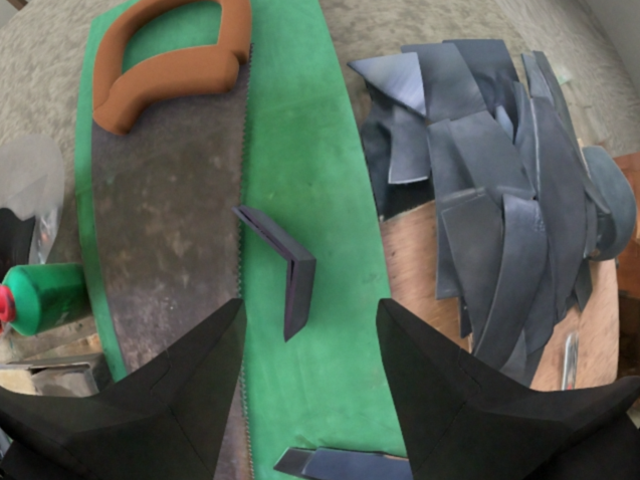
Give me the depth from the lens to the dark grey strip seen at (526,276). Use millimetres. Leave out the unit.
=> 147
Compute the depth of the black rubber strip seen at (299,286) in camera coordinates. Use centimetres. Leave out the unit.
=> 15.4
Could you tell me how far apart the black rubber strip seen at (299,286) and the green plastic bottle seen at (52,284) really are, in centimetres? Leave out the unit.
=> 18.1
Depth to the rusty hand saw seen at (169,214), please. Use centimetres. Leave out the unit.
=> 17.6
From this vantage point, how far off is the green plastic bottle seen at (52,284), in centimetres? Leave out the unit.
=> 14.3
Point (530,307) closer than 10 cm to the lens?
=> Nope
